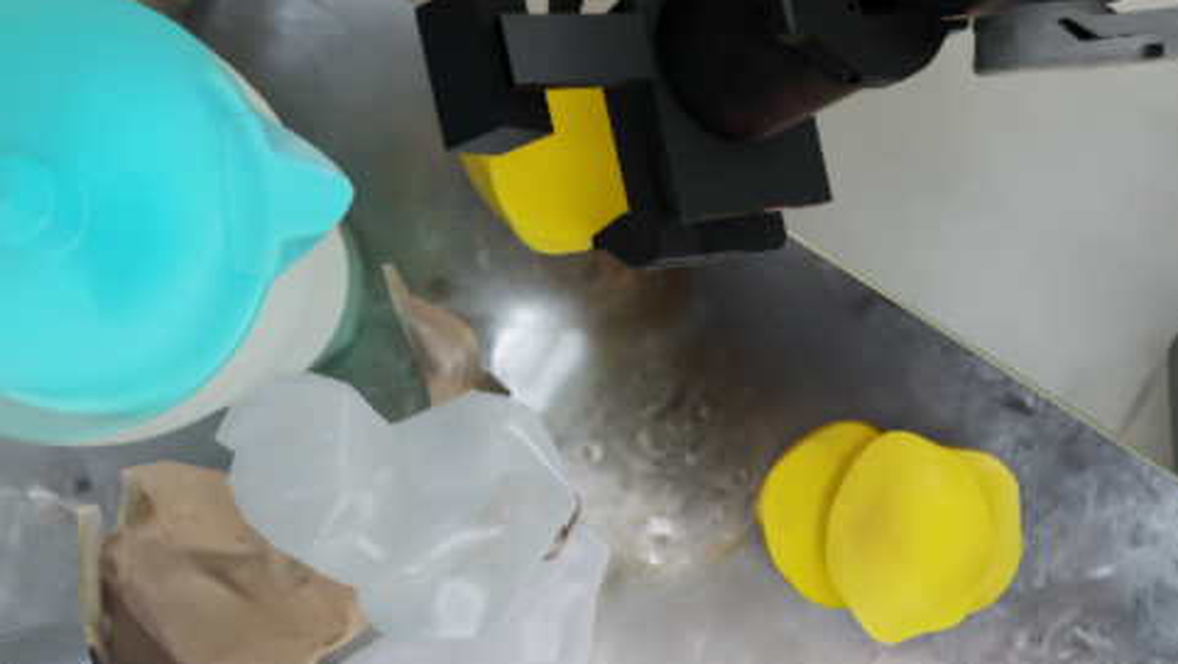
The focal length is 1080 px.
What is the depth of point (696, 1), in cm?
32.3
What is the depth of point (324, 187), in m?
0.325
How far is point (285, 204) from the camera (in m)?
0.325
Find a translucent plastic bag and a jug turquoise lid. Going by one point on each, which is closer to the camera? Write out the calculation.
Translucent plastic bag: at (393, 493), depth ≈ 40.9 cm
Jug turquoise lid: at (15, 243), depth ≈ 30.5 cm
Compare the depths: 30.5 < 40.9
Answer: jug turquoise lid
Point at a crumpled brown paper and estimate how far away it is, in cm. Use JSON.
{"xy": [167, 601], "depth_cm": 44.8}
